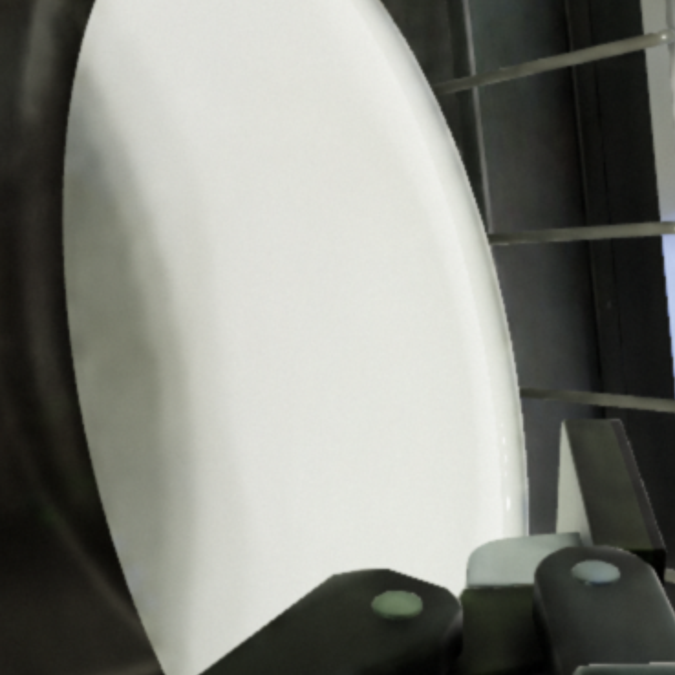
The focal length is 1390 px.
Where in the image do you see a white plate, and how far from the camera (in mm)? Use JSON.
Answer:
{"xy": [282, 308], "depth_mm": 268}

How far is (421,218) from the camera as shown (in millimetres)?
224

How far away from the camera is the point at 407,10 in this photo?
349 millimetres

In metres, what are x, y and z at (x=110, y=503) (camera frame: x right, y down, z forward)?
(-0.053, 0.039, 0.331)

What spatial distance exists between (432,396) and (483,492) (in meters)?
0.021

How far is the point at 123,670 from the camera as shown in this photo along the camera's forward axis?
484 millimetres

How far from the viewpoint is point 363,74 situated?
22.5 cm

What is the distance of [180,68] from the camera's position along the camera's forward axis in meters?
0.282

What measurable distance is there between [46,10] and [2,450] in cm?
14.6

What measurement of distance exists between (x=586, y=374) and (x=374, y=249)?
7.6cm

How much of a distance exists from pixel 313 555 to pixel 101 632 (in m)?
0.234

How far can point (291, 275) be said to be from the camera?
264mm

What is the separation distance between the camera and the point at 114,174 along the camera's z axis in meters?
0.311

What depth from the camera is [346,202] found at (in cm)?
24.5

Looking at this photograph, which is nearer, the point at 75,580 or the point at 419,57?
the point at 419,57

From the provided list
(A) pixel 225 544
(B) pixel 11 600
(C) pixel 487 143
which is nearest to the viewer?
(C) pixel 487 143

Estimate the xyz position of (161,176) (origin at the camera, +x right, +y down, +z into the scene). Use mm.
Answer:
(-37, -34, 303)
